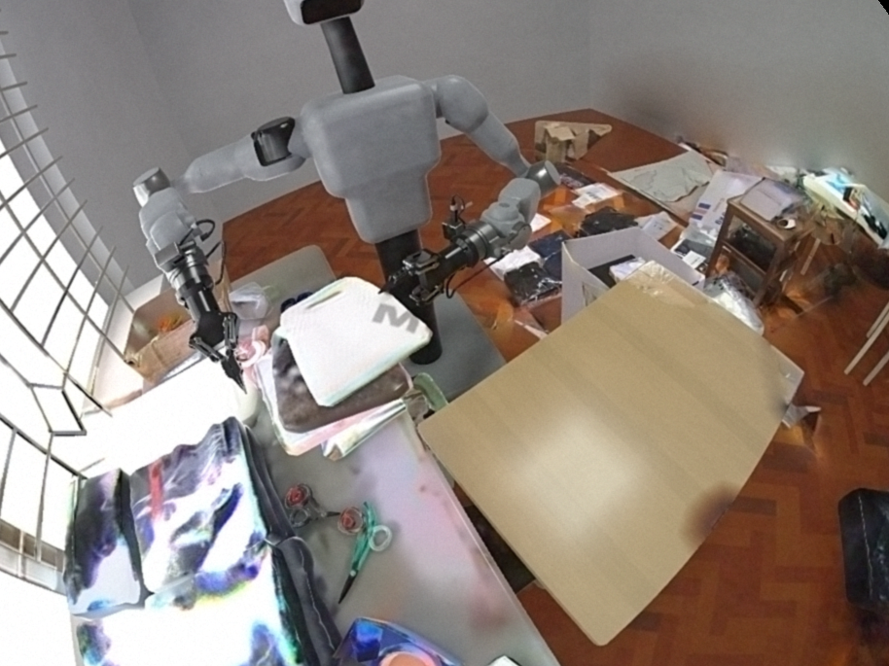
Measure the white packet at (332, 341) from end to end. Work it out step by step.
Physical size: about 19.5 cm
Opposite edges: (297, 365), (396, 300)
Size in pixels = sqrt((396 - 297)^2 + (365 - 300)^2) = 118 px
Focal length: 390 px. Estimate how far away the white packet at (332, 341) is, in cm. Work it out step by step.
Distance from the camera = focal length * physical size / size in pixels = 390 * 19.5 / 118 = 64.4 cm
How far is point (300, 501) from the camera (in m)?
0.59
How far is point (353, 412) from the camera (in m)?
0.56
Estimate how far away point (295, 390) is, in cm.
58.6
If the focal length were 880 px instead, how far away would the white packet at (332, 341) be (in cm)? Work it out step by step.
Distance from the camera = focal length * physical size / size in pixels = 880 * 19.5 / 118 = 145.4 cm
